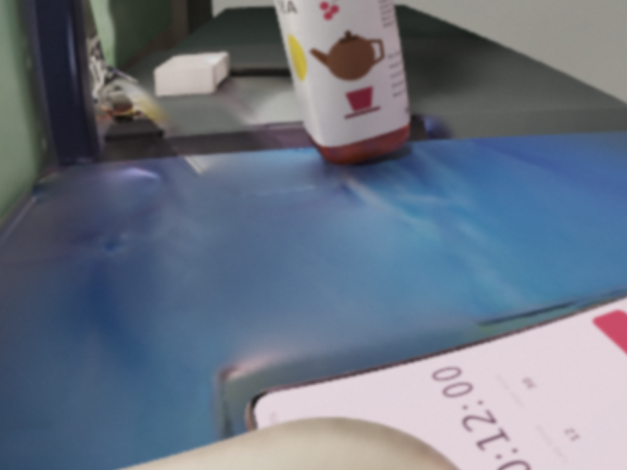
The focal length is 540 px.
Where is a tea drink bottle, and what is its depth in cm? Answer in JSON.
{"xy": [346, 24], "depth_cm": 27.5}
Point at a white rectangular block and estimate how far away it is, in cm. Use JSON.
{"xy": [205, 80], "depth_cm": 49.3}
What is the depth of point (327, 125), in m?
0.301
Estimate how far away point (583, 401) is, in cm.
13.0
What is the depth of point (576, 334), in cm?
15.7
